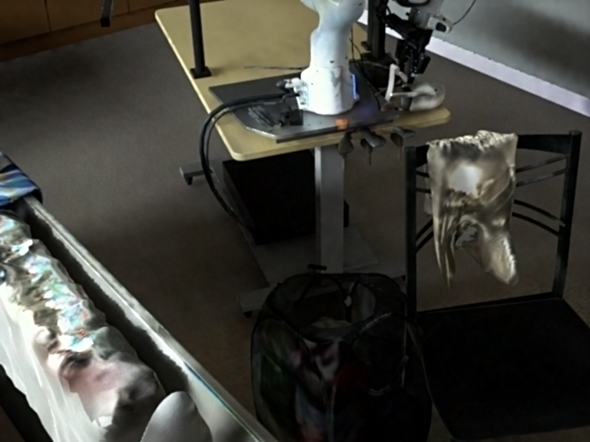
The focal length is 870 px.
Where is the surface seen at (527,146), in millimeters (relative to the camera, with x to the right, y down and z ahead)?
(594, -190, 2230)

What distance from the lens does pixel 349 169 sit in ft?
12.445

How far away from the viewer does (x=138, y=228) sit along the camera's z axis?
136.17 inches

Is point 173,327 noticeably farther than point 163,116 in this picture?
No

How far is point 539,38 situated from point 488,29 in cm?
31.7

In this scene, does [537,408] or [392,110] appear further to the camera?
[392,110]

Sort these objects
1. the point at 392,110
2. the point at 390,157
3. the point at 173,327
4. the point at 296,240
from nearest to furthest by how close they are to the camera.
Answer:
the point at 392,110, the point at 173,327, the point at 296,240, the point at 390,157

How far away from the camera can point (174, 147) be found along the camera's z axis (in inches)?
156.81

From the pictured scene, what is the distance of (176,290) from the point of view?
313.2 cm

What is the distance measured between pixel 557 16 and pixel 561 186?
93.1 cm

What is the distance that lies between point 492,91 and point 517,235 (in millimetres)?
1247

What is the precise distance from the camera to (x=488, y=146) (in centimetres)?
219.5

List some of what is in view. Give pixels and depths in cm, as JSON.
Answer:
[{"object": "beige cloth", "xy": [482, 224], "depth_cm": 228.6}, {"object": "black chair", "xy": [511, 350], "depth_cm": 214.1}]

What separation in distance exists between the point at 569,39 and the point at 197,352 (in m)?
2.380

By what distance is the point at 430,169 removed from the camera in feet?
7.146

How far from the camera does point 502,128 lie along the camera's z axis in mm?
4062

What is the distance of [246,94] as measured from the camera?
2.684 metres

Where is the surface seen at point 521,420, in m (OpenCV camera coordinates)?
(0.510, 0.449, 1.965)
